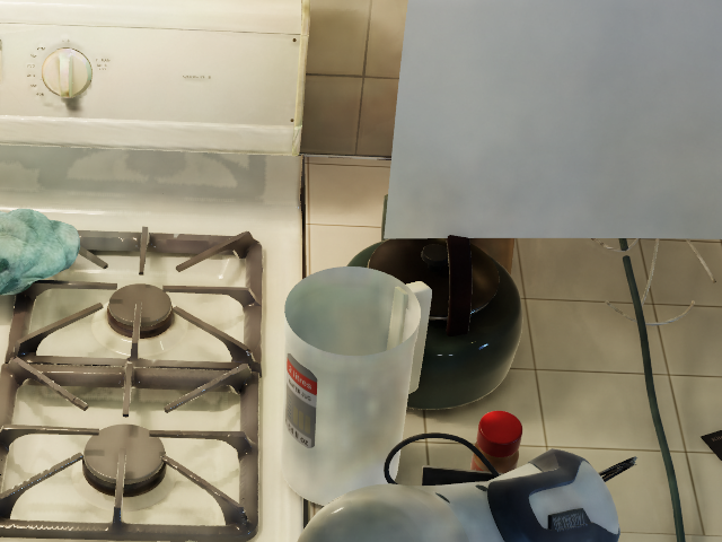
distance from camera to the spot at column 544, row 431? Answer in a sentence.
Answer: Its depth is about 2.00 m.
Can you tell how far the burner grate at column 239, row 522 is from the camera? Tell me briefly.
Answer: Looks like 1.86 m.
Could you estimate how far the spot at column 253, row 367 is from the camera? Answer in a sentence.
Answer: Its depth is about 2.03 m.
